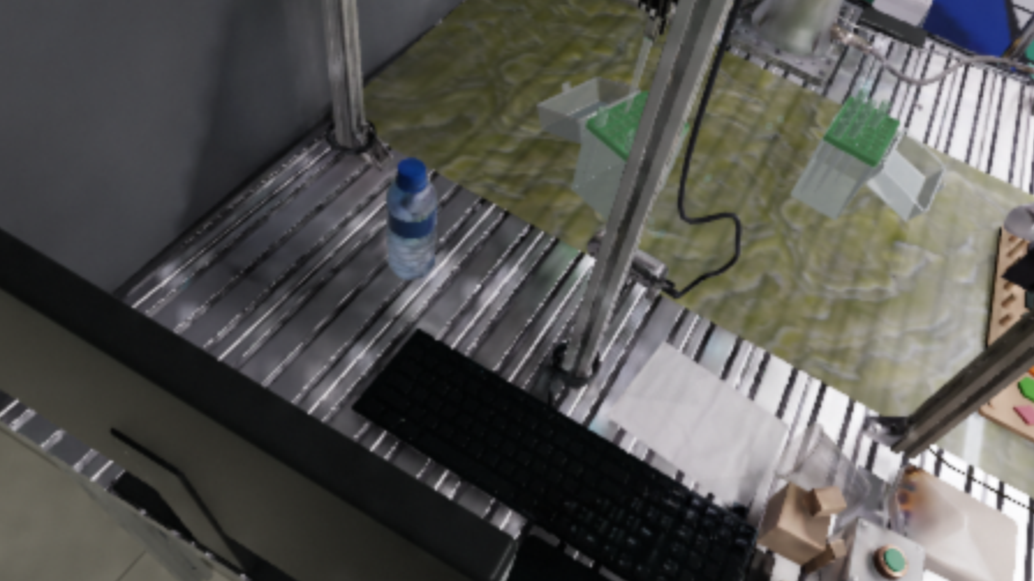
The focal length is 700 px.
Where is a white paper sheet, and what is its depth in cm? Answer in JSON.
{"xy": [683, 390], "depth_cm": 85.7}
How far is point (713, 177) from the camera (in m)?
1.105
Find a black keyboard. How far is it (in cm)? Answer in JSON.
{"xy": [574, 461], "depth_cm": 75.0}
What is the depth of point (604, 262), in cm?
64.4
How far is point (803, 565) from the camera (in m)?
0.769
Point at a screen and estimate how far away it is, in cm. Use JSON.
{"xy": [368, 521], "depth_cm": 31.8}
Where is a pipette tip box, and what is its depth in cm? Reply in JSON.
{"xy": [836, 158], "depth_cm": 102.6}
